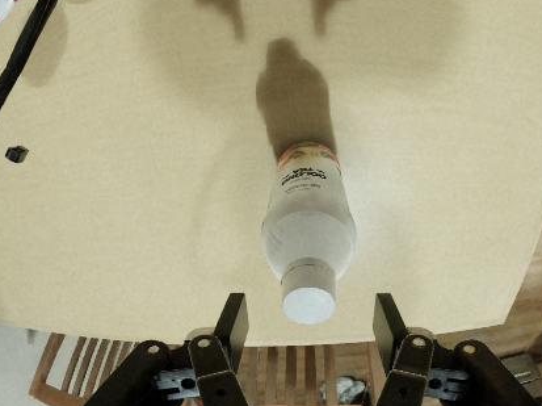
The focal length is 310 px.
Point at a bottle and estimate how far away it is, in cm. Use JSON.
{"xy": [291, 225], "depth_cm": 18.9}
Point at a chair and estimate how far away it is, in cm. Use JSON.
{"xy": [61, 401], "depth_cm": 59.6}
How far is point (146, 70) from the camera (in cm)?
26.9
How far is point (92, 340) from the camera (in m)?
0.755
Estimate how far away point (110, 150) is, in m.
0.318
